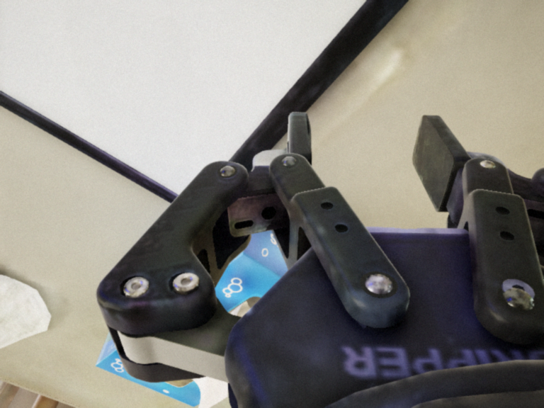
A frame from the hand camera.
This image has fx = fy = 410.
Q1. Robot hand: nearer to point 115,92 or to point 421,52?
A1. point 421,52

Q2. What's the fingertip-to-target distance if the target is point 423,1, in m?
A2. about 0.150 m

